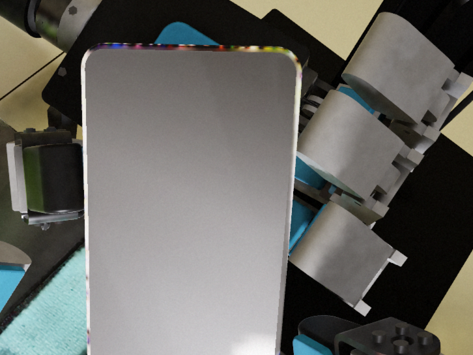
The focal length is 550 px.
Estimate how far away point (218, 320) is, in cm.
19.7
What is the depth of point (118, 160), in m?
0.19
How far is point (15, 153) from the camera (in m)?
0.21
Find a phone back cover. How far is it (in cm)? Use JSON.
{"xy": [166, 299], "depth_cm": 19.8}
